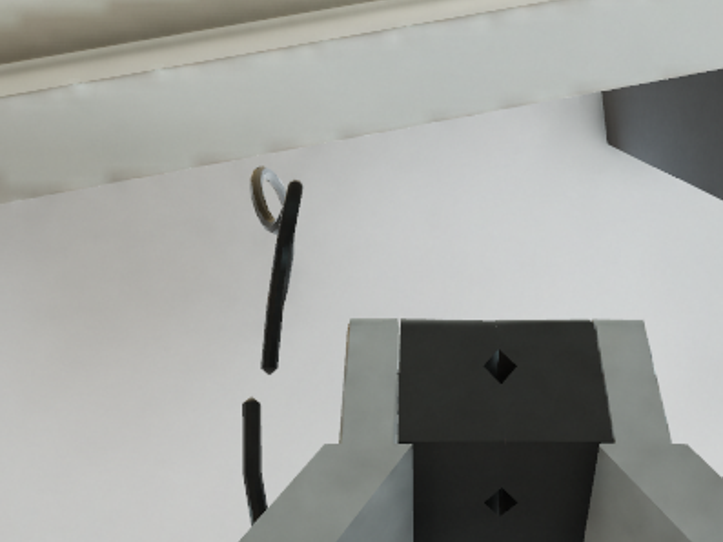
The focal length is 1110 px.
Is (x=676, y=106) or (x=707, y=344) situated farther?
(x=707, y=344)

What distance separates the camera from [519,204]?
1050mm

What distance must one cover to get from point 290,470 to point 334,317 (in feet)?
0.525

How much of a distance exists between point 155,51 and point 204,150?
0.088 ft

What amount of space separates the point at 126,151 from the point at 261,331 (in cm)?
91.4

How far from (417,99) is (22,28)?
0.063 meters

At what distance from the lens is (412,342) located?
4.15 inches

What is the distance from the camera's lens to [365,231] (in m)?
1.035

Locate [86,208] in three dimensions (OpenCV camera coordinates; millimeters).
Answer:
(-241, -56, 991)

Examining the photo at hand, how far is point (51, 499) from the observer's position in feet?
3.489

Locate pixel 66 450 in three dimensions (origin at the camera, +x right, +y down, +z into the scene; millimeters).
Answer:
(-272, 165, 1052)

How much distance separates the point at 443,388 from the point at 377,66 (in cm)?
5.4

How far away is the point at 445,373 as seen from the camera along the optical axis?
0.336ft

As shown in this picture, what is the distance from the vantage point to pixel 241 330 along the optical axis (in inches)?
41.10

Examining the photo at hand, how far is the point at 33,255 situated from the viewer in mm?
996

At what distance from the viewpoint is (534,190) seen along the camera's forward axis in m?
1.048

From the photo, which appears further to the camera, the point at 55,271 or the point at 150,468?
the point at 150,468

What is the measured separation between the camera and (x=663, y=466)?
9.3cm

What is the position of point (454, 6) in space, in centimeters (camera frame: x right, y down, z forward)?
(1.3, -3.7, 15.5)

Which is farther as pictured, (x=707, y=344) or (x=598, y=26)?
(x=707, y=344)

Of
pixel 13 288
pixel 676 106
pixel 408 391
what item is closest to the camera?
pixel 408 391

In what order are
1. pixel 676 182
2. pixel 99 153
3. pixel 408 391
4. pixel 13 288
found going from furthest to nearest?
pixel 676 182
pixel 13 288
pixel 99 153
pixel 408 391

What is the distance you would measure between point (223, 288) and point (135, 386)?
123 millimetres
